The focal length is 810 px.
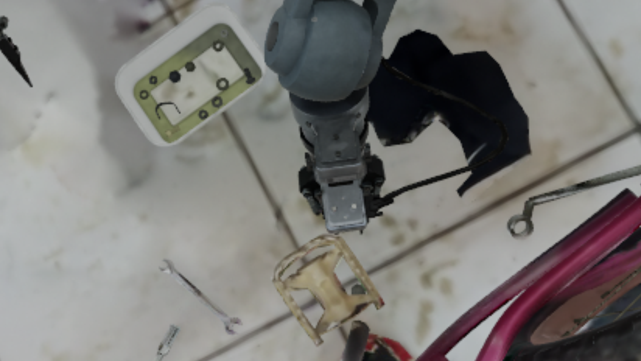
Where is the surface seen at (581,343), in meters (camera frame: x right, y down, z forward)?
(0.167, 0.106, 0.544)

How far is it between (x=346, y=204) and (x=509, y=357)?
0.264m

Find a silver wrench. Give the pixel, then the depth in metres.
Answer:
(193, 291), 1.047 metres

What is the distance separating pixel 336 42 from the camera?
700mm

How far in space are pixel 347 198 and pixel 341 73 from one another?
167 millimetres

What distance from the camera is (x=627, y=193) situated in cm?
70.0

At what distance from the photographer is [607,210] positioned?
707 mm

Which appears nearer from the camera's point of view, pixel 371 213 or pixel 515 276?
pixel 515 276

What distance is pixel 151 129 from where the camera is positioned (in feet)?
3.482

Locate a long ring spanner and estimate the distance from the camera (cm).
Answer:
(585,185), 103.8 cm

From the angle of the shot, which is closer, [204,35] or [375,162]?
[375,162]

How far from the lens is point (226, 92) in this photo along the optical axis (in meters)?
1.084

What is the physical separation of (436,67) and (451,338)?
0.416 metres

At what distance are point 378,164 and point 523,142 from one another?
0.813ft

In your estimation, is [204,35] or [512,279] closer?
[512,279]

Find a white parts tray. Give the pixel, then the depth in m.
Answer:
(206, 30), 1.095 m

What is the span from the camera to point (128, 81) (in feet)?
3.516

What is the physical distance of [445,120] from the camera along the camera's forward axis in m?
1.063

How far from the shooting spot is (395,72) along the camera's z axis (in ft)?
2.762

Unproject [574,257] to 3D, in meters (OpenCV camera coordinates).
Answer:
(0.186, 0.058, 0.627)
